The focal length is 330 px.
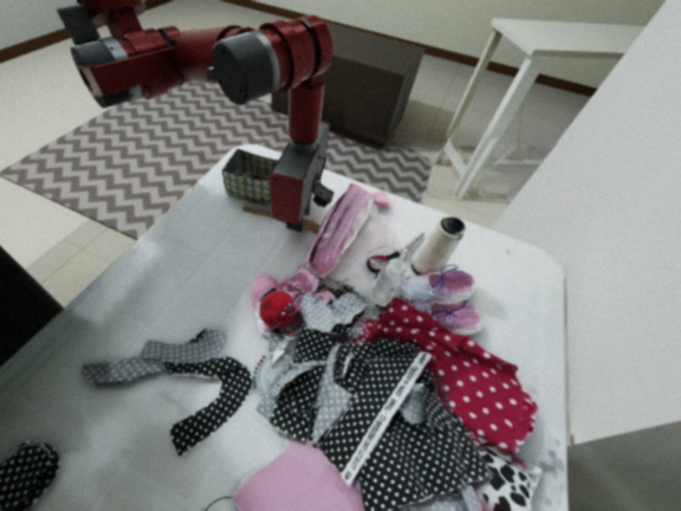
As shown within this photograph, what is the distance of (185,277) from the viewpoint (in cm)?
50.3

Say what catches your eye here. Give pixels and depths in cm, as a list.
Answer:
- pink trimmed clear pouch (339, 220): 51.6 cm
- polka dot fabric scrap (335, 407): 39.8 cm
- red polka dot fabric (460, 370): 46.5 cm
- black polka dot strip (233, 381): 42.3 cm

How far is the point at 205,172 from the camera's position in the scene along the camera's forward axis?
5.564ft

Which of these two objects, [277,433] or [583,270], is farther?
[583,270]

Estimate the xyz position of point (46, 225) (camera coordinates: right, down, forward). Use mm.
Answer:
(-1333, -136, 1341)

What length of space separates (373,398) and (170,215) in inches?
18.09

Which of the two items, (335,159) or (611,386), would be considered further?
(335,159)

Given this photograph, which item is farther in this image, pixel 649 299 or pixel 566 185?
pixel 566 185

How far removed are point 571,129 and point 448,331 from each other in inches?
29.88

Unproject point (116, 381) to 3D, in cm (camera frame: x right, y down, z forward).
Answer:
(-28.7, 16.0, 38.8)

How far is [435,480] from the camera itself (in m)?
0.37

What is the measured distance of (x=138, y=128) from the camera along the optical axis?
184.2 centimetres

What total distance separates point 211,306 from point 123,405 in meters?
0.16

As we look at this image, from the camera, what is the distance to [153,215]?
1.46 m

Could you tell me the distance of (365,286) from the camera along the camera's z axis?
1.815 ft

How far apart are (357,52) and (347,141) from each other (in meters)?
0.47

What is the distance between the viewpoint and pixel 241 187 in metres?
0.59

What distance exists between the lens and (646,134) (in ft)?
1.98
